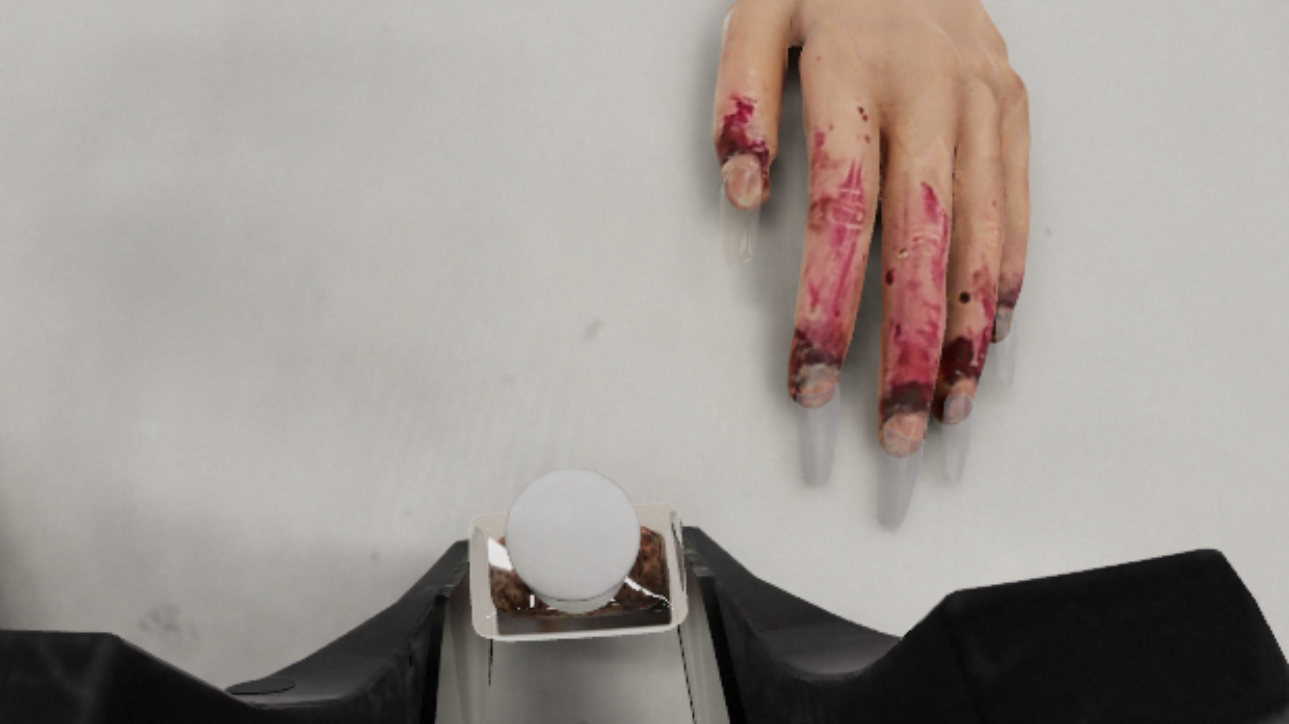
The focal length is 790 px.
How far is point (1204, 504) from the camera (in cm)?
19.1
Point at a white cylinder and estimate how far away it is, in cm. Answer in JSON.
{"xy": [599, 533], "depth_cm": 8.9}
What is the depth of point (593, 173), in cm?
20.3
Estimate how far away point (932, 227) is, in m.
0.169
